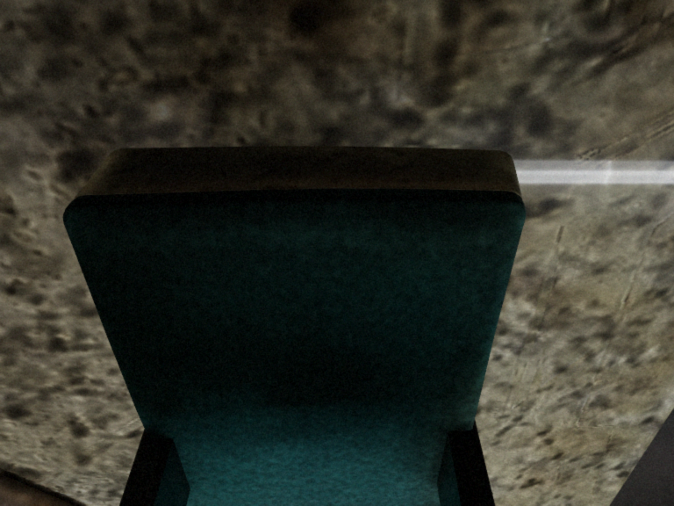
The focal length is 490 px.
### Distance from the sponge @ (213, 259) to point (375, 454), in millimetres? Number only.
63

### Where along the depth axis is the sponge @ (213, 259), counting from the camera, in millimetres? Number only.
77

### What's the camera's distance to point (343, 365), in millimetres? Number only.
93

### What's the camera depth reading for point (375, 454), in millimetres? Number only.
111

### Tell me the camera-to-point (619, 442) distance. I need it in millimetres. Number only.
226

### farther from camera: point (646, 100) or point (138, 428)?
point (138, 428)

